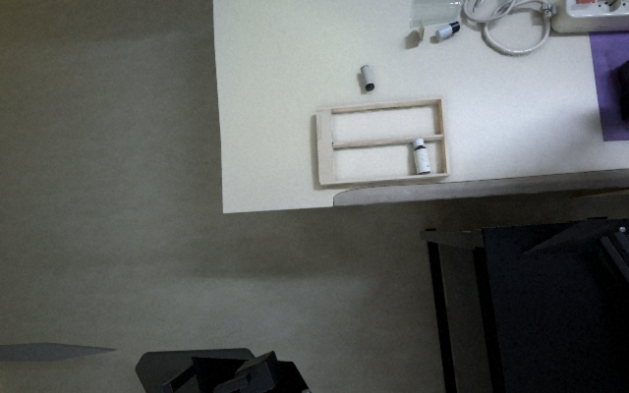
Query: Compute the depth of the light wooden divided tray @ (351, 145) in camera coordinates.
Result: 0.640 m from the camera.
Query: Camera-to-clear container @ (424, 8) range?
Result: About 0.592 m.
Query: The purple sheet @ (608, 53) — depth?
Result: 0.567 m or so.
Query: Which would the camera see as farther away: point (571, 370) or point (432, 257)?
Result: Point (432, 257) is further away.
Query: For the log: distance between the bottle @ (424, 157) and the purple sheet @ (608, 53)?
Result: The distance is about 0.436 m.
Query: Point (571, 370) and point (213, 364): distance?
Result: Approximately 0.691 m.
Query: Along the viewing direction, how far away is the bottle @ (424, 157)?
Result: Around 0.583 m.
